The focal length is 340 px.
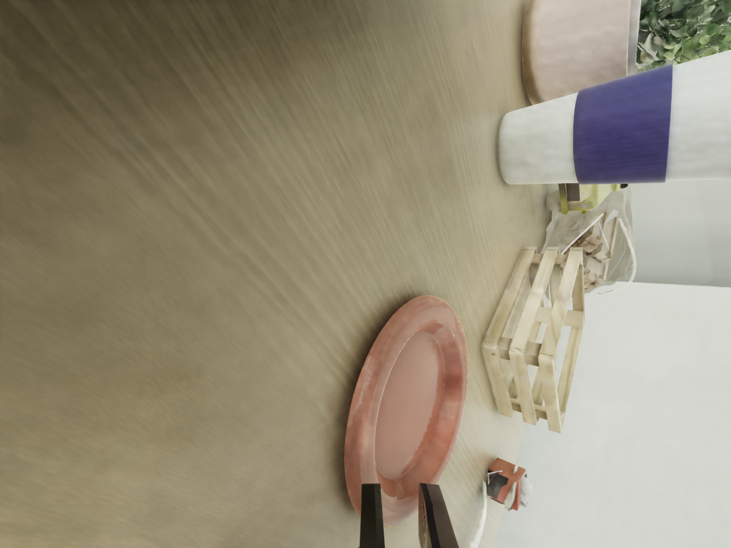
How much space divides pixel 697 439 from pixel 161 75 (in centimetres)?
65.7

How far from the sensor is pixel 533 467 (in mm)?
500

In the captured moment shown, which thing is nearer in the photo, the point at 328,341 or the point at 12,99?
the point at 12,99

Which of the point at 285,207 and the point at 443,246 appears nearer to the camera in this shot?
the point at 285,207

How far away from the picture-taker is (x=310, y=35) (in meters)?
0.139

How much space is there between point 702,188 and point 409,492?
0.674 meters

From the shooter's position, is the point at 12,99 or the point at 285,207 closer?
the point at 12,99

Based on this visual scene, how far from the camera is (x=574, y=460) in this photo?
1.589ft

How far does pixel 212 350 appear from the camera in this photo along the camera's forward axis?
116mm

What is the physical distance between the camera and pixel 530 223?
42.6cm

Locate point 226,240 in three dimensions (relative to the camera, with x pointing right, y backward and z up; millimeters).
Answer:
(-47, -117, 12)

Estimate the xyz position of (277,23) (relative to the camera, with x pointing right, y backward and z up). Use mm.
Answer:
(-32, -126, 92)

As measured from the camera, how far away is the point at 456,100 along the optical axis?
0.243 meters

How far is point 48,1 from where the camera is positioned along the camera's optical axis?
0.079m

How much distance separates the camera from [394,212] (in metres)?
0.194

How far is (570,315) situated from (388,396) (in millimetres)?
328

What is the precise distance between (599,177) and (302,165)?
26.1 centimetres
